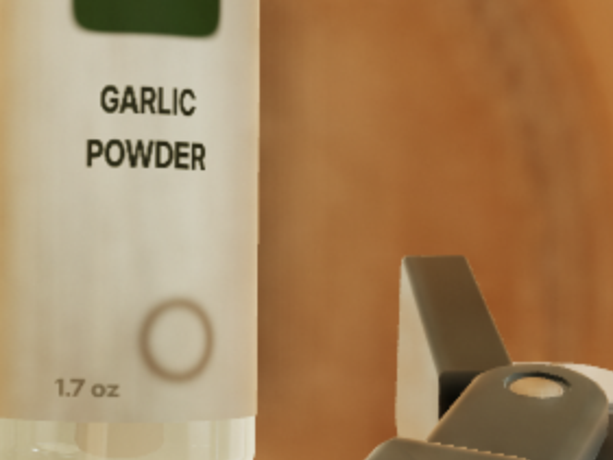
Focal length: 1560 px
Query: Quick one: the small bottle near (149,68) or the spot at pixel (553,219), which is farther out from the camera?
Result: It would be the spot at pixel (553,219).
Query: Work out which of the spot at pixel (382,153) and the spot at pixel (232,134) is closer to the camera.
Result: Going with the spot at pixel (232,134).
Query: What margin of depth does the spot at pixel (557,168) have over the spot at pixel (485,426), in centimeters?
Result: It's 15.5 cm farther away.
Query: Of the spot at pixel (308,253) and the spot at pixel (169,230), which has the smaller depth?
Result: Should be the spot at pixel (169,230).
